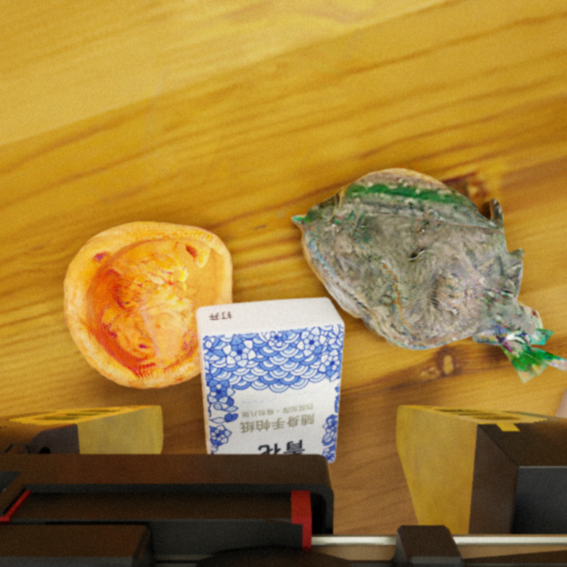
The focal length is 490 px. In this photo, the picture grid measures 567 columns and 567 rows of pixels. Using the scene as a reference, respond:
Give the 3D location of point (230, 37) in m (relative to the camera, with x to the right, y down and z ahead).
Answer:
(-0.014, -0.065, 0.130)

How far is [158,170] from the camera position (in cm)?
14.5

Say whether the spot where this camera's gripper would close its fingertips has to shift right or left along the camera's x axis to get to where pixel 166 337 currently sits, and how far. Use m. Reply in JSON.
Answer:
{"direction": "left", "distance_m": 0.037}

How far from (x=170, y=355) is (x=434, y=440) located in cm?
8.6

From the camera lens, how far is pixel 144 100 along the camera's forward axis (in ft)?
0.447

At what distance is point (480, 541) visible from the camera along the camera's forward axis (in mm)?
71

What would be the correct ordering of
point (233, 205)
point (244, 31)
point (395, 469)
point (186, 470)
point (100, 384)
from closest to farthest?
point (186, 470), point (244, 31), point (233, 205), point (100, 384), point (395, 469)

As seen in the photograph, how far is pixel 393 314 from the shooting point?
0.460 feet

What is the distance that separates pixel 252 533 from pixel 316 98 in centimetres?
11.1

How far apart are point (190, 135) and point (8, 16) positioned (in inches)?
2.10

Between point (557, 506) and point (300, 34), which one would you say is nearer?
point (557, 506)

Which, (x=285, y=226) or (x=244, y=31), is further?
(x=285, y=226)

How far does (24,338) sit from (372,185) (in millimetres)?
128

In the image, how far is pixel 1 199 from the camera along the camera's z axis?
0.148 metres

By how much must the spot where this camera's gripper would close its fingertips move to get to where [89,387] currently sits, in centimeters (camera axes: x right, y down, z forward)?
(-6.9, -0.9, 1.7)

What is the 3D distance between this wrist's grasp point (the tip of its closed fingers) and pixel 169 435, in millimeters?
52

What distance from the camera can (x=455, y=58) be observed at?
0.132 m

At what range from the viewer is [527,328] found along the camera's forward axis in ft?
0.490

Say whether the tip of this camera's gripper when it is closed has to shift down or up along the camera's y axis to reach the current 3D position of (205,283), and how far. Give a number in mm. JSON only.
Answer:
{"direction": "up", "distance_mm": 47}

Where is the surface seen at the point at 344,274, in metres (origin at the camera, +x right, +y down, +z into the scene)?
(0.017, -0.003, 0.135)

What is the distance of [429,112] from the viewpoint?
0.138 meters

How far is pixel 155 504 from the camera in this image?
0.229 feet

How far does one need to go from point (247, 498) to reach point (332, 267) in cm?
7.6

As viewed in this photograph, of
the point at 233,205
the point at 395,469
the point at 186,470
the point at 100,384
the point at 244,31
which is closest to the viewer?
the point at 186,470

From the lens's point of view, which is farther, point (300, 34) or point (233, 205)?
point (233, 205)

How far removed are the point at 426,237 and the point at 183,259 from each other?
0.240 ft

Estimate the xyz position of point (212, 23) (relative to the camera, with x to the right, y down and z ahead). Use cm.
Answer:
(-1.9, -6.8, 12.8)
